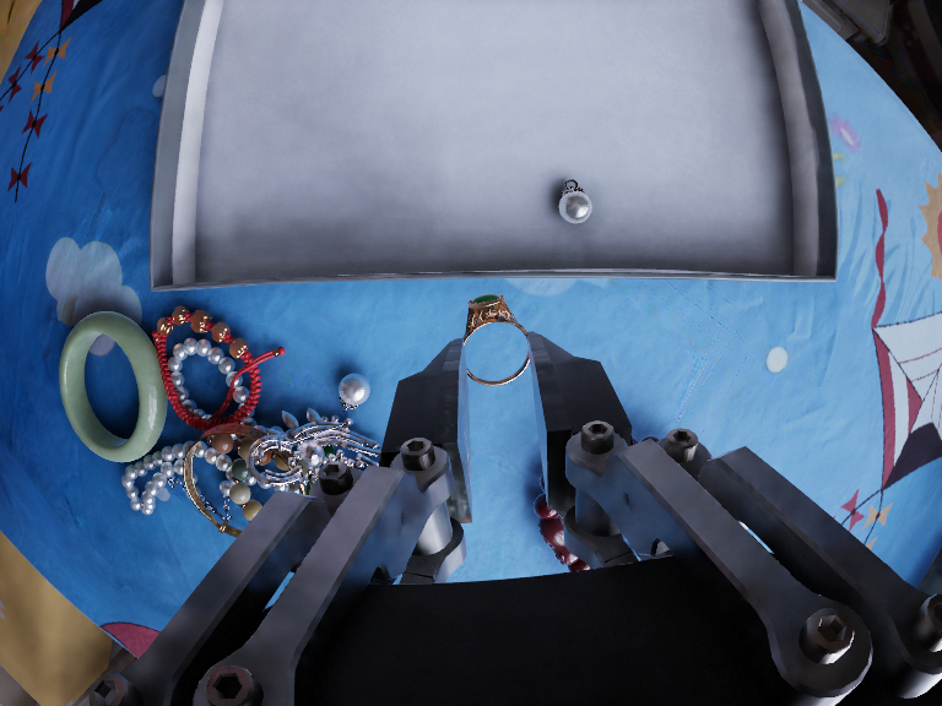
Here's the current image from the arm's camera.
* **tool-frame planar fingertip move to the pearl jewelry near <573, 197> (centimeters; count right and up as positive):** 3.4, 3.8
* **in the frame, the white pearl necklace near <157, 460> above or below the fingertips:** below
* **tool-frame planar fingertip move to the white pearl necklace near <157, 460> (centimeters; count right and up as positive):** -17.1, -7.9
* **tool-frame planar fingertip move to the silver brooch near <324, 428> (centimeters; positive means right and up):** -7.1, -5.6
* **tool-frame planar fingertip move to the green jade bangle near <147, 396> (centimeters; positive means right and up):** -16.3, -4.2
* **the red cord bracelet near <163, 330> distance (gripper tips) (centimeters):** 16.6
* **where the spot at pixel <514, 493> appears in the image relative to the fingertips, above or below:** below
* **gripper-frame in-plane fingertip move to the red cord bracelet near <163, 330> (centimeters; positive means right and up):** -15.7, -1.5
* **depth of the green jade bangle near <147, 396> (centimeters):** 18.4
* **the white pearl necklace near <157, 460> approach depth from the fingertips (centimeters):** 3.1
